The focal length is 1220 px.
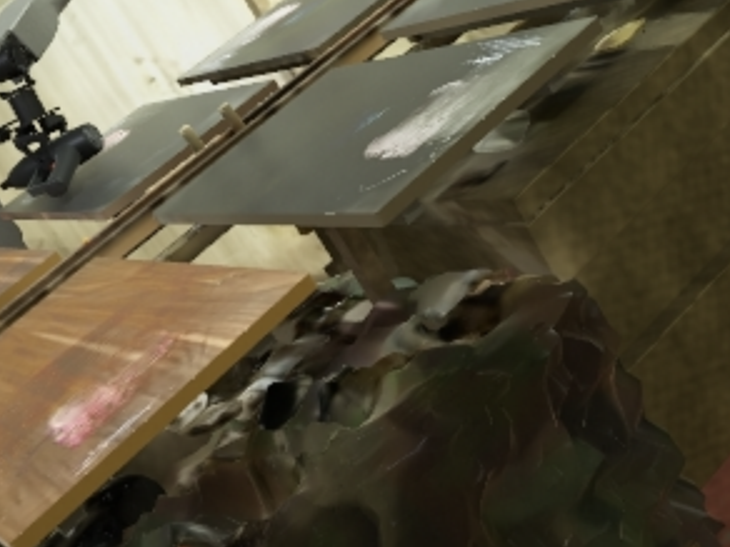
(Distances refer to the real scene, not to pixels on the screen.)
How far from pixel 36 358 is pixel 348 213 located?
18.34 inches

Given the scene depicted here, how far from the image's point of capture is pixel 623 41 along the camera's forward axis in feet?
7.383

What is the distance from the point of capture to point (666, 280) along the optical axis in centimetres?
214.9

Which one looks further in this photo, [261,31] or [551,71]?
[261,31]

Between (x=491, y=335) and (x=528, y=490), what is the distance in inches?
9.31

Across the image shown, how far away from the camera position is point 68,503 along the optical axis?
1148 millimetres

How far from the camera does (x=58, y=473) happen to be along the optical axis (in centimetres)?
119.3

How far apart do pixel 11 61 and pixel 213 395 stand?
75.3 centimetres

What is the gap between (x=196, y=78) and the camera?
2.667 m

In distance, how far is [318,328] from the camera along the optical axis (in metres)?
2.259

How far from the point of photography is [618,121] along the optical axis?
80.74 inches

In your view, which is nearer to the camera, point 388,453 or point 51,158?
point 388,453

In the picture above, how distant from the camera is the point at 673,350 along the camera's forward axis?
2107mm

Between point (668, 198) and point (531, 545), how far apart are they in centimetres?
67.9

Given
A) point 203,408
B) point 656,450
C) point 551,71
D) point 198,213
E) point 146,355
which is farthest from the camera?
point 203,408

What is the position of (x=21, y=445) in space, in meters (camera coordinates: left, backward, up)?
(0.372, -1.310, -0.187)

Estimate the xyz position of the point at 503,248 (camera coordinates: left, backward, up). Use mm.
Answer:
(-227, -2027, 41)
